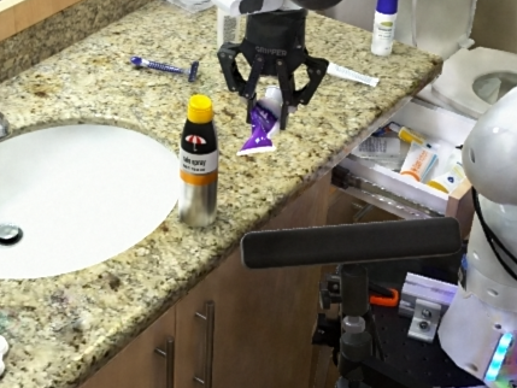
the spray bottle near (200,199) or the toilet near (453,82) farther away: The toilet.
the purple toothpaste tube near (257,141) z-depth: 1.2 m.
